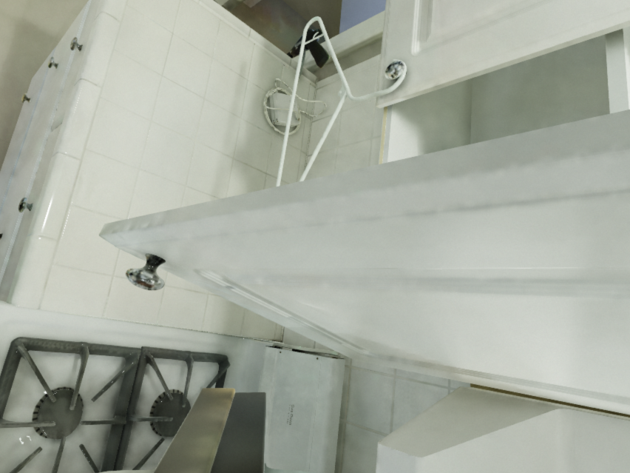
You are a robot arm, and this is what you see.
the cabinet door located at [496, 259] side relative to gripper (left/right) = right
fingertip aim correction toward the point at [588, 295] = 5.3 in right, 0.9 in up
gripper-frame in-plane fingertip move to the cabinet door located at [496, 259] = 3.7 in right, 1.4 in up
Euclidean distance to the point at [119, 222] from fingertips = 11.0 in
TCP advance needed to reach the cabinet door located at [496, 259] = 3.0 in
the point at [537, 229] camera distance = 5.2 in
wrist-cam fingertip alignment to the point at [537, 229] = 3.6 in right, 1.8 in up
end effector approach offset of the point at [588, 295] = 3.2 in
